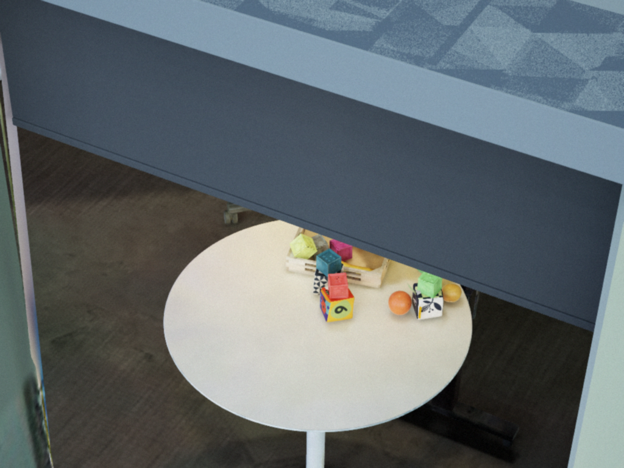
Operator: depth from camera for the orange ball at (397, 302)
(in meters)
Robot: around 4.22 m
Operator: The blue block at (329, 261): more than 3.3 m from the lens or not? (yes/no)
Robot: yes
Operator: Estimate depth: the picture cube at (333, 308). (in meters)
Robot: around 4.20 m
Operator: What distance separates the red block at (340, 280) from the blue block at (329, 261) (meters)?
Robot: around 0.09 m
